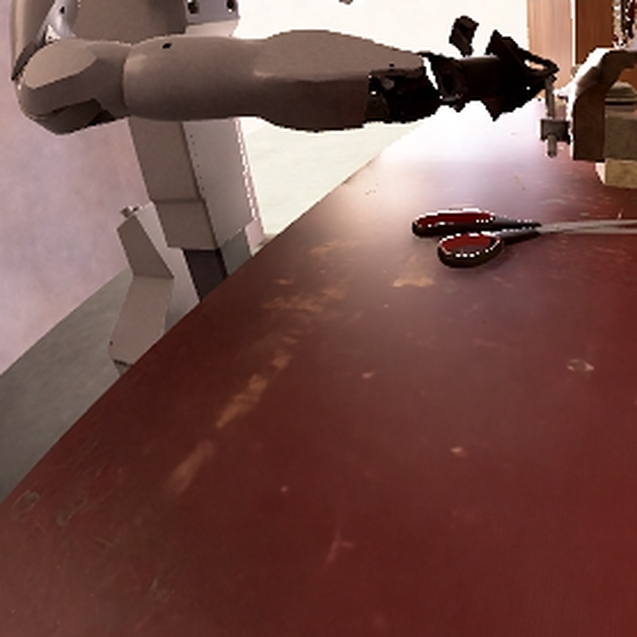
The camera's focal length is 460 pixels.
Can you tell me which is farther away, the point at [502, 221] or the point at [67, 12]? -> The point at [67, 12].
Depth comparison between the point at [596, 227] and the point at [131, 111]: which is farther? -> The point at [131, 111].
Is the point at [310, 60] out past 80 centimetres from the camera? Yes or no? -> No.
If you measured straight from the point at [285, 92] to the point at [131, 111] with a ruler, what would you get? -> Roughly 18.7 centimetres.
